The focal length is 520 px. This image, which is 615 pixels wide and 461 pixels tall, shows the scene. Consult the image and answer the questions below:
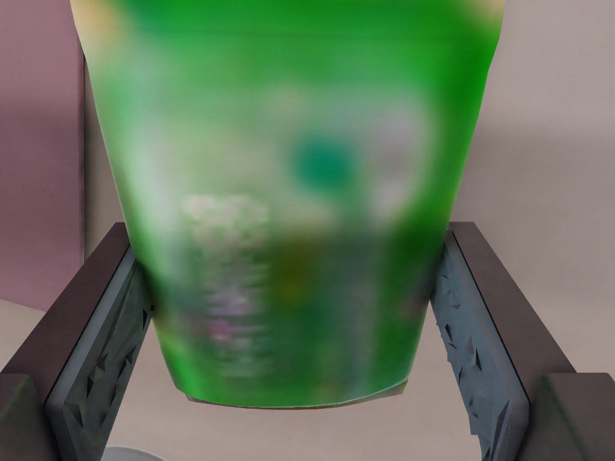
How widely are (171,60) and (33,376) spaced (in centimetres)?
4.0

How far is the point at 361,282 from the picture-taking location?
0.09 m

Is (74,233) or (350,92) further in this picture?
(74,233)

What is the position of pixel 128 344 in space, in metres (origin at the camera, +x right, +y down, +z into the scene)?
(-0.027, 0.017, 0.078)

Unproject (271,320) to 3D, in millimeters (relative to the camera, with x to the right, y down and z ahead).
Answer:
(-6, 15, 89)

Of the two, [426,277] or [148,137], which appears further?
[426,277]

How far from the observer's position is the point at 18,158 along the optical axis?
16.2cm

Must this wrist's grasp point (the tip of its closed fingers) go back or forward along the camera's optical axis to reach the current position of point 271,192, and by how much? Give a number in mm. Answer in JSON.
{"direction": "back", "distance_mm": 25}

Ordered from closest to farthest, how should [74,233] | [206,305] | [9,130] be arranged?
[206,305] < [9,130] < [74,233]

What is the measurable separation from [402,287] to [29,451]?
58mm

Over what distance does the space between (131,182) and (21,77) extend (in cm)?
9.8

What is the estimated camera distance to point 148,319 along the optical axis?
87 millimetres

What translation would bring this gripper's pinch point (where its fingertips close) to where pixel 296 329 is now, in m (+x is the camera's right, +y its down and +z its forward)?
(0.000, 0.012, -0.003)

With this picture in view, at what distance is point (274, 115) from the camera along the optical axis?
6.3 cm

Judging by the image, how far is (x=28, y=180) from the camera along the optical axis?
6.58 inches

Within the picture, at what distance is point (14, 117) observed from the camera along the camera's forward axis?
0.15 metres

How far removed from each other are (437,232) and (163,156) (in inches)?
1.67

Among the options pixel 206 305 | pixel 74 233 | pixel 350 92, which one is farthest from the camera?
pixel 74 233

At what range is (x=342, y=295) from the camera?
0.09 meters

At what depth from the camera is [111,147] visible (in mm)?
68

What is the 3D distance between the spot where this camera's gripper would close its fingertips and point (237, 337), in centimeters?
1.7

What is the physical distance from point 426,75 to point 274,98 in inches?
0.74

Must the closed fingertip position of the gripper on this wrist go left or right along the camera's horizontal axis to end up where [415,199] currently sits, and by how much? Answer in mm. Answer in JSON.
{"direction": "right", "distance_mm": 18}

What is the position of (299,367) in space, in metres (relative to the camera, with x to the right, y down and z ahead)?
(-0.001, 0.026, 0.099)

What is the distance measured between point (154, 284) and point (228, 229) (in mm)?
19

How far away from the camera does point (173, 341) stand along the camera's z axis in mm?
95

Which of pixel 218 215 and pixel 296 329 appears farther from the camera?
pixel 296 329
